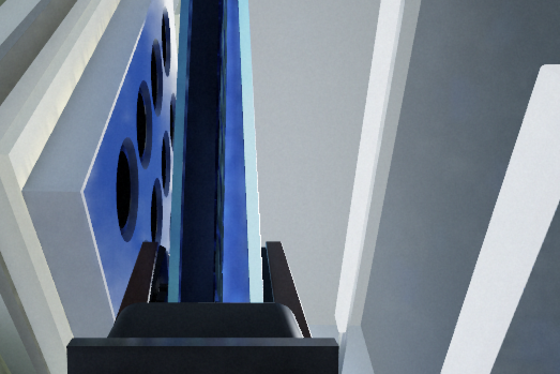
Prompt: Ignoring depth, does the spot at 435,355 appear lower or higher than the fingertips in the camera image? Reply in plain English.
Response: The spot at 435,355 is lower in the camera image.

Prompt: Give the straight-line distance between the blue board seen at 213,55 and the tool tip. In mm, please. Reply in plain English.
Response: The blue board seen at 213,55 sits 66 mm from the gripper's fingertips.

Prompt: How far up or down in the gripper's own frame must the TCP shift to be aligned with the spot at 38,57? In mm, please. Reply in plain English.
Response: The TCP, moving up or down in the end effector's frame to center on the spot at 38,57, needs to go 29 mm up.

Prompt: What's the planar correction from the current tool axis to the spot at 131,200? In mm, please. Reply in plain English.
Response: To line the gripper up with the spot at 131,200 in its own frame, it should move 43 mm left and 41 mm down.

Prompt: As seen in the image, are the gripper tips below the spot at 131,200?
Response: Yes.

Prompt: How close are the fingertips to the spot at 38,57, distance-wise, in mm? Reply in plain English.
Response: From the end effector fingertips to the spot at 38,57 it is 152 mm.

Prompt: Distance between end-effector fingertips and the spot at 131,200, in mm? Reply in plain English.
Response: The spot at 131,200 is located 126 mm from the end effector's fingertips.

